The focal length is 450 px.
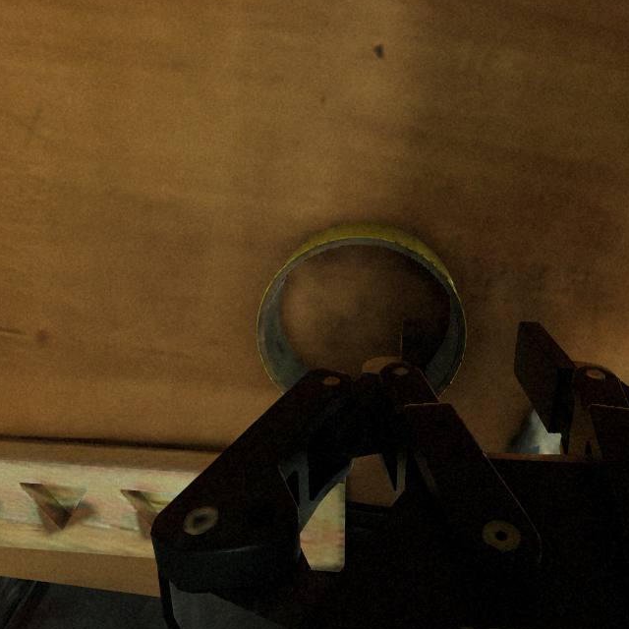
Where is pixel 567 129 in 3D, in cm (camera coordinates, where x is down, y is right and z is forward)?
(-7.3, 10.0, 15.9)

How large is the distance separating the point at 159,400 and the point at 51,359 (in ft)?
0.170

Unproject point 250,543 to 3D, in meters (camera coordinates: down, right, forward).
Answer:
(0.035, -0.009, 0.076)

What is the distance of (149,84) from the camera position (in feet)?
0.593

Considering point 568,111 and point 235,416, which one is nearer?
point 568,111

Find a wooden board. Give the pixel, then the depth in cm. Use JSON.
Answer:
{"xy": [110, 490], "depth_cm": 23.7}

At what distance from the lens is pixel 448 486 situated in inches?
3.06

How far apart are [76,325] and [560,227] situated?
21.9 cm

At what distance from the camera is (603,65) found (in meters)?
0.149

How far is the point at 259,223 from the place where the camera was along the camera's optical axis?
0.195 meters

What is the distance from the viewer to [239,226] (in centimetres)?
19.7

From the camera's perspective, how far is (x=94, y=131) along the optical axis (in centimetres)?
19.1

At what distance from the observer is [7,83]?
0.190 metres

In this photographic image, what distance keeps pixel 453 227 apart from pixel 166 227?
0.121 metres

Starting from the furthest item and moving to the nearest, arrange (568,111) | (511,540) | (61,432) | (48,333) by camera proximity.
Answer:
(61,432) → (48,333) → (568,111) → (511,540)

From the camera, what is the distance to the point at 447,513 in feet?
0.246

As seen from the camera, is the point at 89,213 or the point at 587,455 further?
the point at 89,213

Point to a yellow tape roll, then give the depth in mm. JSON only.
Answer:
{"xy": [385, 237], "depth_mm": 166}

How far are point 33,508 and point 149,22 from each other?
0.737 ft
